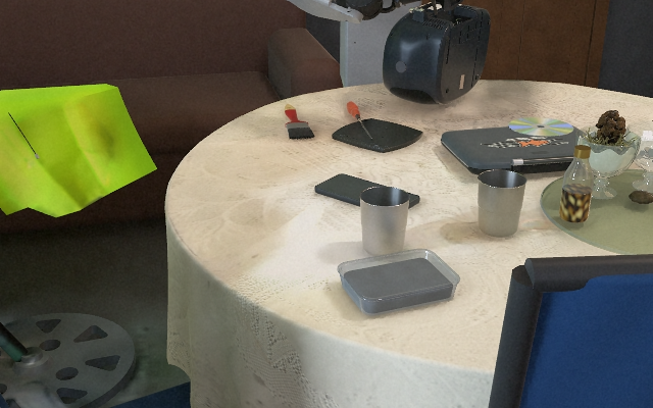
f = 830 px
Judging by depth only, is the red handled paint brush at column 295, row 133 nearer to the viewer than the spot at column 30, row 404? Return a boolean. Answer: true
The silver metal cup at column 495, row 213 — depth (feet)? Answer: 3.9 feet
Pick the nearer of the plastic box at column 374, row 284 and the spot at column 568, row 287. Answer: the spot at column 568, row 287
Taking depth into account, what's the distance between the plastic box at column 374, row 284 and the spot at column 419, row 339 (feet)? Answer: 0.3 feet
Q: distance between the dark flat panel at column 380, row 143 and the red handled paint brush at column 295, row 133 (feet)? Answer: 0.6 feet
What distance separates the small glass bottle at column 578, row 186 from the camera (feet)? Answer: 4.0 feet
